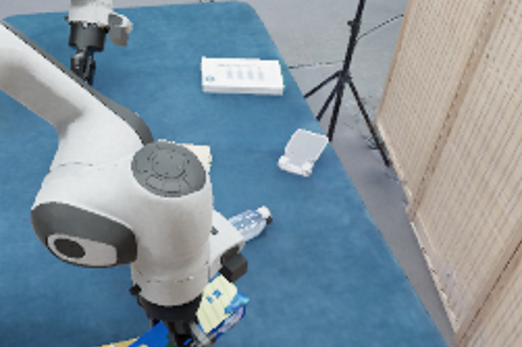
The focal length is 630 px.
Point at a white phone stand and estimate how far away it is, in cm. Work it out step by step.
Position in the image: (304, 144)
Edges: (291, 172), (313, 132)
Apparent size = √((313 - 291)² + (172 - 132)²) = 46 px
Actual size ≈ 9.3 cm
Depth = focal length · actual size / apparent size = 630 · 9.3 / 46 = 127.4 cm
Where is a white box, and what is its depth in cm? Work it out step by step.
Position in the image: (244, 79)
Edges: (202, 74), (284, 77)
Apparent size = √((284 - 202)² + (77 - 74)²) = 82 px
Actual size ≈ 19.9 cm
Depth = focal length · actual size / apparent size = 630 · 19.9 / 82 = 152.9 cm
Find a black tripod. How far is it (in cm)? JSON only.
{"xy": [344, 75], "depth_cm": 221.4}
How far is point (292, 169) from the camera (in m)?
1.29
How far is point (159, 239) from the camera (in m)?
0.59
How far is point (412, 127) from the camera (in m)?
2.20
